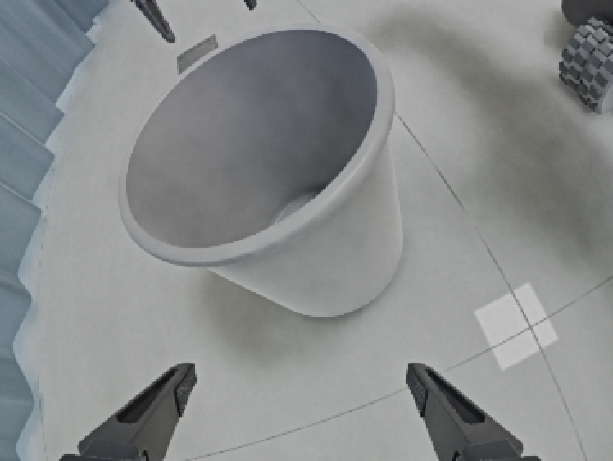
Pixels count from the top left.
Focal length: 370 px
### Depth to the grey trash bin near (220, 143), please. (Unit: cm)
38

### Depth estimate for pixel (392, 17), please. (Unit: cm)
63

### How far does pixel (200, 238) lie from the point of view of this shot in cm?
35

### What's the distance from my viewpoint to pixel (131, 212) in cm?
26

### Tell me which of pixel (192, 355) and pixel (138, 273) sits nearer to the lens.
pixel (192, 355)

